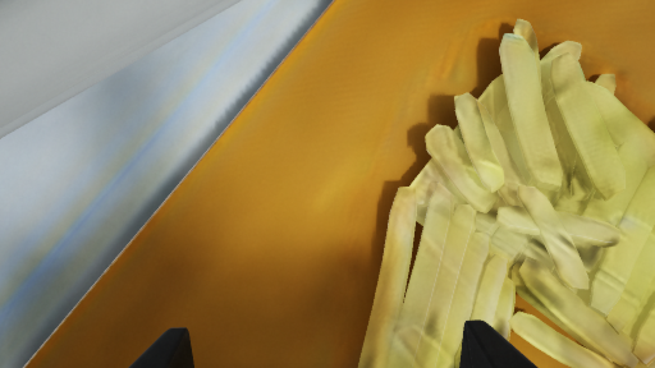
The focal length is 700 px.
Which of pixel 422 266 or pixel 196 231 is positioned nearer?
pixel 422 266

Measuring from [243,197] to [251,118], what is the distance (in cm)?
2.1

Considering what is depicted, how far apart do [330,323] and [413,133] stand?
1.93 inches

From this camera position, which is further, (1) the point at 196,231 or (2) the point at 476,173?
(1) the point at 196,231

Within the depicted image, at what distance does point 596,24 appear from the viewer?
167mm

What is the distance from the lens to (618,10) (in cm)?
16.7

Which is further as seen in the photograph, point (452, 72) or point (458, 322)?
point (452, 72)

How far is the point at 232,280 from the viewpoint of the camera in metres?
0.17

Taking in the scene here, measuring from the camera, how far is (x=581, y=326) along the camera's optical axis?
0.461 ft

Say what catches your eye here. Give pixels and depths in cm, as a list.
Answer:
- pale yellow strip [623, 263]: 14.0 cm

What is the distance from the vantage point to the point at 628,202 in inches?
5.73

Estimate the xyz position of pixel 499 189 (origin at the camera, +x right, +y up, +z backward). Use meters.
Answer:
(0.036, -0.001, -0.148)

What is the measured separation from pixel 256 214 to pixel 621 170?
8.3cm

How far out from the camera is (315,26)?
0.597 feet

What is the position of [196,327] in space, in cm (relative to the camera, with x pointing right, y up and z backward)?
(-3.1, -3.4, -16.5)

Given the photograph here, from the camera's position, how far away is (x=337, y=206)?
167mm

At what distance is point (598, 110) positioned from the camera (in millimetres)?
150

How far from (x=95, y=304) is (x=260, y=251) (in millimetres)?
43
